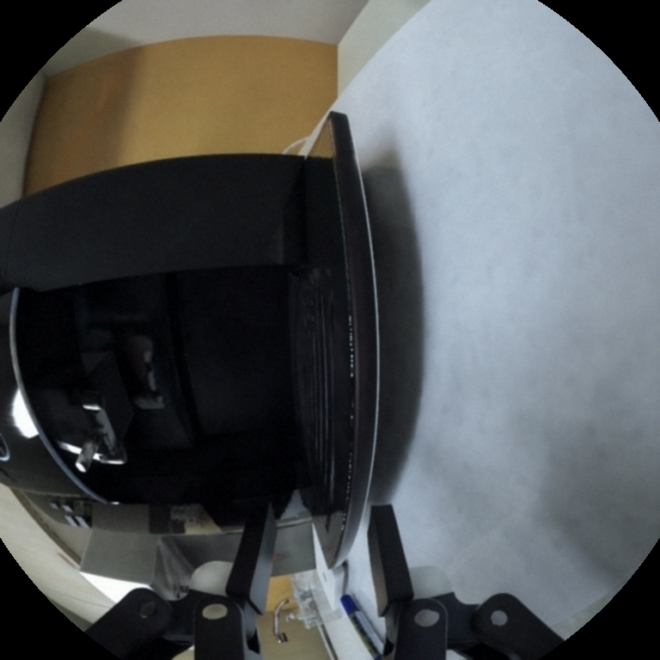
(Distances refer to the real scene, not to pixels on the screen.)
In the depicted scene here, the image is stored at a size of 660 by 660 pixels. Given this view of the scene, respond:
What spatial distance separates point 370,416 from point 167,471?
7.23 inches

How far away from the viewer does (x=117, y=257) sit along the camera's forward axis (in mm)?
99

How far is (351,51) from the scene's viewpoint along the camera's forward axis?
361 mm

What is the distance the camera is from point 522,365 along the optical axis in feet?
0.213

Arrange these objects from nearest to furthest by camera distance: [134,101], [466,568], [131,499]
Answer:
[466,568], [131,499], [134,101]

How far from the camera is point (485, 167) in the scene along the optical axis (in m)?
0.066

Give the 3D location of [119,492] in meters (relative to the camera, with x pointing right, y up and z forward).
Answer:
(-0.160, -0.123, 0.132)

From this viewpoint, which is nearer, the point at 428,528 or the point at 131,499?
the point at 428,528

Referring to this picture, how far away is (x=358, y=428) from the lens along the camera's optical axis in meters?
0.083

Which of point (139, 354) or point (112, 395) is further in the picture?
point (139, 354)

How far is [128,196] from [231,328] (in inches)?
4.76

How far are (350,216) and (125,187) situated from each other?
0.121 metres

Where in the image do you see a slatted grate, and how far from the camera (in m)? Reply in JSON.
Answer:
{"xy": [296, 298], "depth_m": 0.162}

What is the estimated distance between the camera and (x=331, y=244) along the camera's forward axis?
9.2cm

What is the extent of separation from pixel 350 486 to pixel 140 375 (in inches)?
6.14

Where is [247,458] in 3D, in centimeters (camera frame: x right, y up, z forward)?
(-6.6, -10.3, 19.3)

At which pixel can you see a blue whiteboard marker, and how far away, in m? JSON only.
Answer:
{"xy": [366, 628], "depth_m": 0.171}

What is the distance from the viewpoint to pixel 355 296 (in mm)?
78

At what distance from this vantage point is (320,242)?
0.345ft
